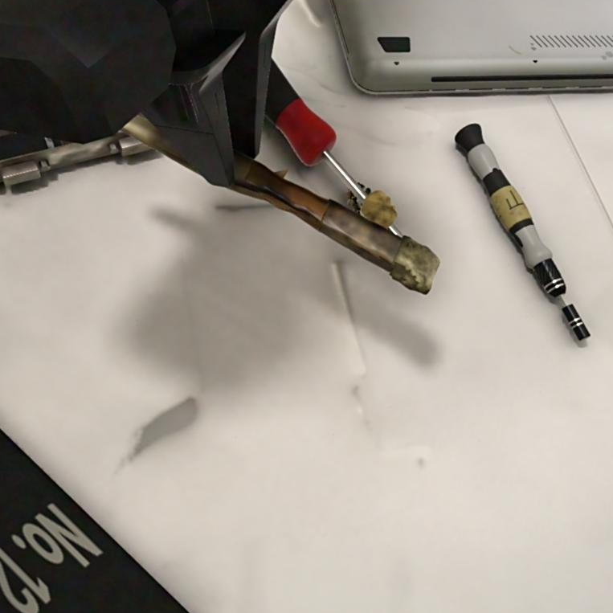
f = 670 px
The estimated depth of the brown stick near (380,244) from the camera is 27.8cm.
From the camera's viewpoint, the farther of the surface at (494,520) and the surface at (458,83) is the surface at (458,83).
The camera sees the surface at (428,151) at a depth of 40.3cm.
